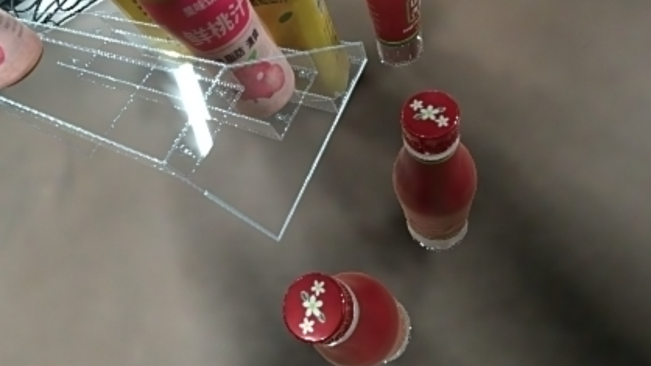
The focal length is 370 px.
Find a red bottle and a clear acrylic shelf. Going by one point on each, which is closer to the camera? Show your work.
Red bottle: pixel (443, 207), depth ≈ 22.3 cm
Clear acrylic shelf: pixel (111, 61), depth ≈ 31.7 cm
Compare the depths: 22.3 < 31.7
Closer: red bottle
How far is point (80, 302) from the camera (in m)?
0.398
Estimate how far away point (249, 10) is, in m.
0.266
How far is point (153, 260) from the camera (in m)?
0.397
